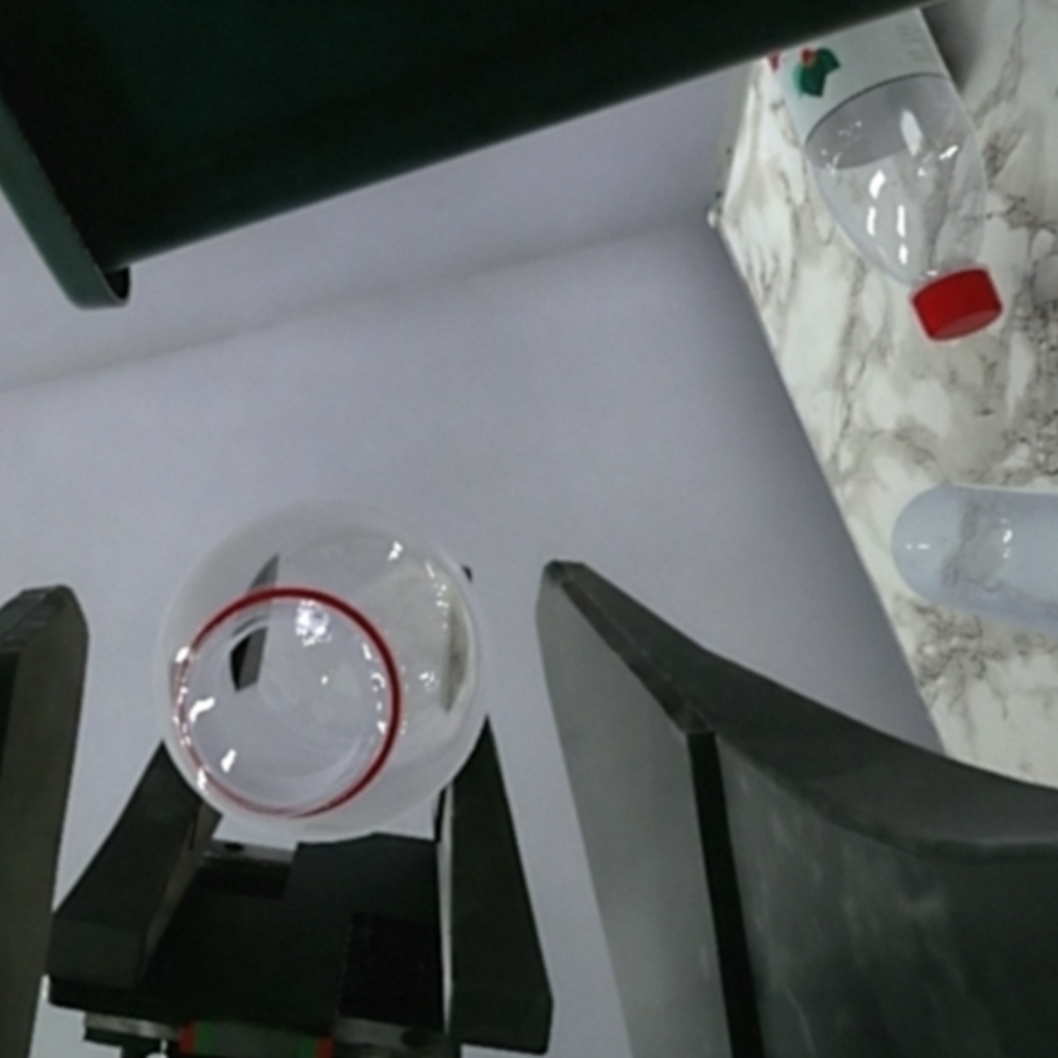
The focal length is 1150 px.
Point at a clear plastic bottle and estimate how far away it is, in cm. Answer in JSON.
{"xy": [379, 713], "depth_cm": 14.5}
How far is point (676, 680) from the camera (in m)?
0.10
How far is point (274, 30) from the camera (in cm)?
25.5
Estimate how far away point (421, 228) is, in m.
0.86
